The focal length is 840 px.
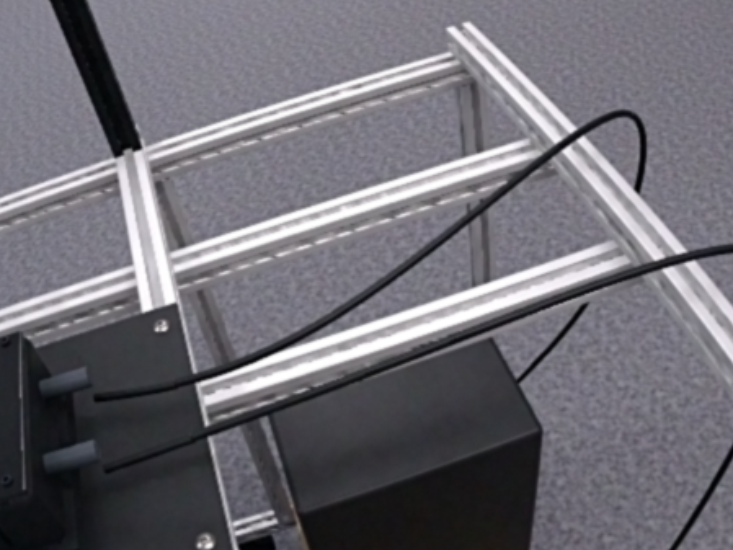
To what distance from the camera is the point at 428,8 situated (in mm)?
1896

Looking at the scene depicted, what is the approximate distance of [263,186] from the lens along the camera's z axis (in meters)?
1.496

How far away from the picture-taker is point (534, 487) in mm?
704

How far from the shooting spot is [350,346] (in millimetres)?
433

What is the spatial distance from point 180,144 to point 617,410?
716 millimetres

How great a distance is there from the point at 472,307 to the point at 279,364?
10.5cm

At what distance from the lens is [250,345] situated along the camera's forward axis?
48.29 inches

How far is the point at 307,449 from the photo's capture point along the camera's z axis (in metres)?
0.663

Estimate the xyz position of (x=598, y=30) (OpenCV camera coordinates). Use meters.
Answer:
(0.515, -0.521, 1.736)

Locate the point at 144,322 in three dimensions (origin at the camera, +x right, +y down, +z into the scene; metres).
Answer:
(-0.115, 0.024, 0.424)

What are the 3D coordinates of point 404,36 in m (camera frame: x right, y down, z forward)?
(0.094, -0.522, 1.816)

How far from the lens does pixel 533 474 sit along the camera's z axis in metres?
0.688

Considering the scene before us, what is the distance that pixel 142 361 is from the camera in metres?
0.404

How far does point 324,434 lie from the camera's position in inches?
26.42

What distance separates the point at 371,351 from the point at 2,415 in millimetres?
187

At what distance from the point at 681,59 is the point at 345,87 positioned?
4.119ft
